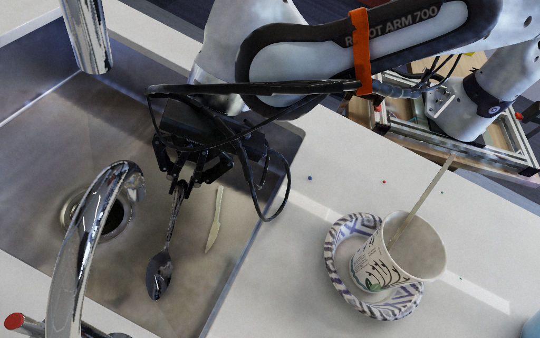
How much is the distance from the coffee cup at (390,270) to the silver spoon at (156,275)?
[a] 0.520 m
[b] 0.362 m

[b] 0.362 m

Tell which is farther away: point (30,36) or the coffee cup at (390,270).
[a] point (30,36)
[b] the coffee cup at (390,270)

[a] point (30,36)

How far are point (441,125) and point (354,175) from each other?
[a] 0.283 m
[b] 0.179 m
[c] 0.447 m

[c] 0.447 m

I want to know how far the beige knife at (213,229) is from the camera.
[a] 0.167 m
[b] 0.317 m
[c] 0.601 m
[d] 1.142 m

[c] 0.601 m

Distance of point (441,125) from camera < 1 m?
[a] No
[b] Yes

[b] Yes

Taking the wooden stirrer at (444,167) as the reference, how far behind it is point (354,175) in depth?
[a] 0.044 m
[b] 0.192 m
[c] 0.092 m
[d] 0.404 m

[b] 0.192 m

